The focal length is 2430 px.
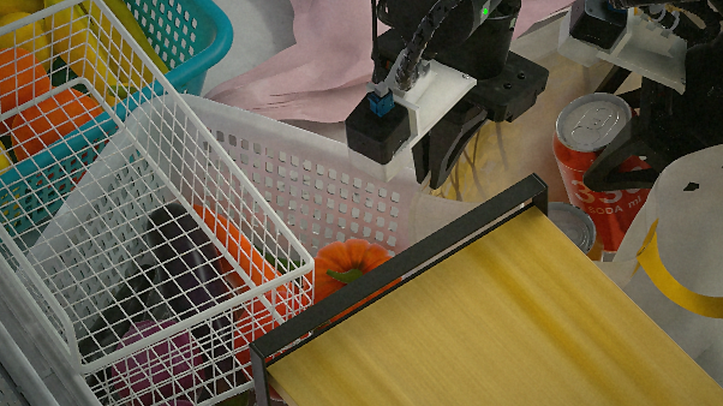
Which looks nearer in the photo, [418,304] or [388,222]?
[418,304]

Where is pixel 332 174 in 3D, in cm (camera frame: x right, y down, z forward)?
(-2.3, -2.2, 190.1)

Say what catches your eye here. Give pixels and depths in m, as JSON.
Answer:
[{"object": "wooden shelf rack", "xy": [462, 365], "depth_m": 1.359}, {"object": "white wire basket", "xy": [125, 351], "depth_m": 1.315}, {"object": "white plastic basket", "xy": [402, 180], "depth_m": 1.759}]

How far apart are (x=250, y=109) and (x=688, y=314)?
0.382 meters

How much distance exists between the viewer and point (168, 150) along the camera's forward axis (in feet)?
6.022

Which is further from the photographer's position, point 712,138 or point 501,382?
point 712,138

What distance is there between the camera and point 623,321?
4.509 ft

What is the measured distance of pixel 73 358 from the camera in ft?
4.258

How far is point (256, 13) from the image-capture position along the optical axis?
2.015 meters

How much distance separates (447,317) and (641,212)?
11.35 inches

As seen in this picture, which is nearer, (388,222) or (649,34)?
(649,34)

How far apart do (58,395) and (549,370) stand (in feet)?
0.893

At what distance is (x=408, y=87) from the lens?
1463 mm

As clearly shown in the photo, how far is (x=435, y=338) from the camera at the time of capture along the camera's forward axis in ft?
4.501

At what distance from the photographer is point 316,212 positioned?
1878 millimetres

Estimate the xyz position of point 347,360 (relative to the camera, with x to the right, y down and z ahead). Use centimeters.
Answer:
(-0.8, 8.9, 136.4)

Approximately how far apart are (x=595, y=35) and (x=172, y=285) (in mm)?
376

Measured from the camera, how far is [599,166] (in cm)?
168.0
